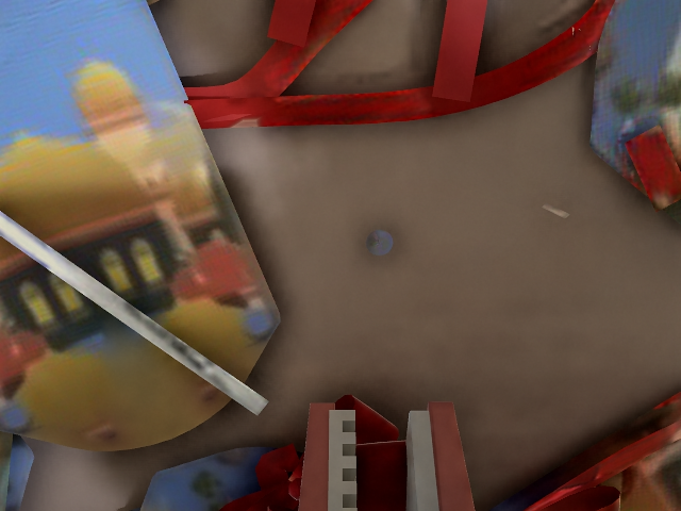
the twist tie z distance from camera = 13.7 cm
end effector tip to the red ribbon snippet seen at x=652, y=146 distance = 6.8 cm
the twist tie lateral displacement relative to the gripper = left: 3.0 cm
